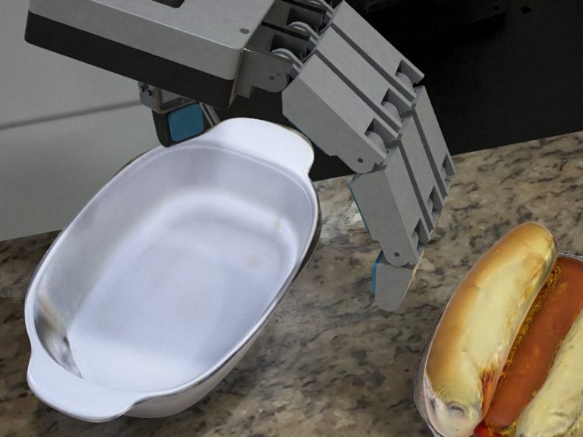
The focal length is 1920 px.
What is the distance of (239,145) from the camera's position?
1.208 meters

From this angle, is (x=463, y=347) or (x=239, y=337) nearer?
(x=463, y=347)

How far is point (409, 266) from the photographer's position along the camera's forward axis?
1.000 metres

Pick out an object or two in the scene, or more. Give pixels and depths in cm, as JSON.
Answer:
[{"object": "hot dog", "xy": [463, 348], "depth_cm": 107.5}, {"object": "white oval serving dish", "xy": [140, 267], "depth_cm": 121.3}]

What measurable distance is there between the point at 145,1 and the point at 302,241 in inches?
10.28

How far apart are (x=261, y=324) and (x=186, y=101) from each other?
0.138 meters

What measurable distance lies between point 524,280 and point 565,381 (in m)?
0.070

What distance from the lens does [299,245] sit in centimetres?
119.4

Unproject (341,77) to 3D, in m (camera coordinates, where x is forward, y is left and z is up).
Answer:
(0.988, -0.026, 0.072)

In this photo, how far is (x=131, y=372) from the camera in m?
1.163

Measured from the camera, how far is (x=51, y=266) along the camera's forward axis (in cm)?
115.7

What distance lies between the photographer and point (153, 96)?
1.116m

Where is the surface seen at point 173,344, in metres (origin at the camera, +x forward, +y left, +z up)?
(1.176, 0.072, -0.077)

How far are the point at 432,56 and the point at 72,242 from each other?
0.954 metres

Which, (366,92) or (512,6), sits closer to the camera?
(366,92)

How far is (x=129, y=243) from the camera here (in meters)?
1.217

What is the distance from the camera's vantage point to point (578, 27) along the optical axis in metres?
2.087

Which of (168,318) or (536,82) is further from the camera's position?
(536,82)
